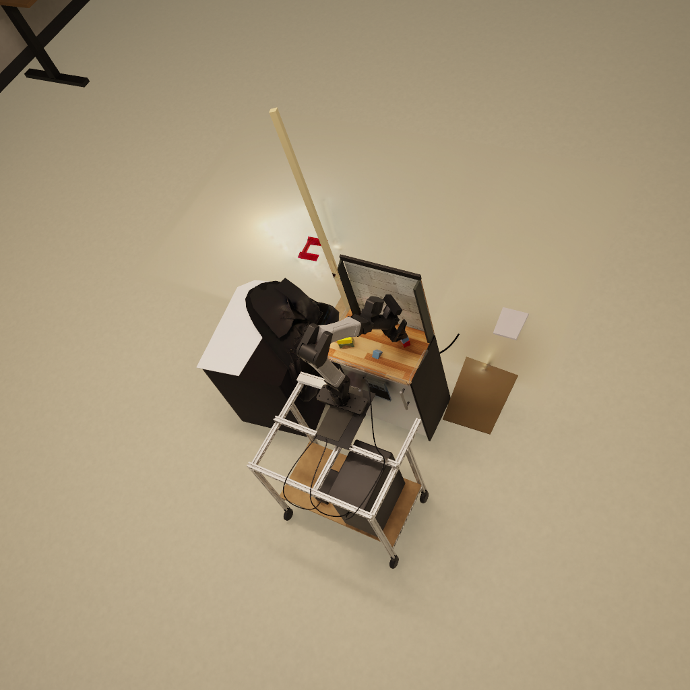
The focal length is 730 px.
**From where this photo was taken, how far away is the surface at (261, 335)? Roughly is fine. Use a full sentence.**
Relative to the camera, the surface at (261, 335) sits at a depth of 10 feet.

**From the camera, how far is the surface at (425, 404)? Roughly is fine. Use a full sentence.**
From where the picture was taken, the surface at (425, 404) is about 10 feet away.

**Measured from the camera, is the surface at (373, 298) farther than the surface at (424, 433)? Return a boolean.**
False

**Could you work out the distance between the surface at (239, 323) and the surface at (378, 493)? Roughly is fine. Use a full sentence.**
A straight line from the surface at (239, 323) to the surface at (378, 493) would be 3 feet long.

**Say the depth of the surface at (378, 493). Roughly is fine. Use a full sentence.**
Judging by eye, the surface at (378, 493) is 9 feet from the camera.

